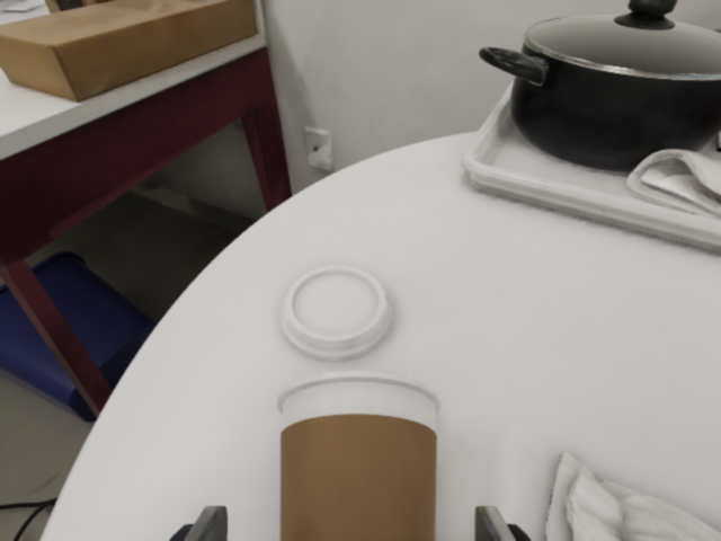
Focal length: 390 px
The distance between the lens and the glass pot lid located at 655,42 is 0.403 metres.
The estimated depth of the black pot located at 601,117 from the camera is 0.413 metres.
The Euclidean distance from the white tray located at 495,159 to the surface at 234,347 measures 0.375 metres.
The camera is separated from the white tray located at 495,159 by 0.483 metres.
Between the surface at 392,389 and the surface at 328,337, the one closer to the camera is the surface at 392,389.
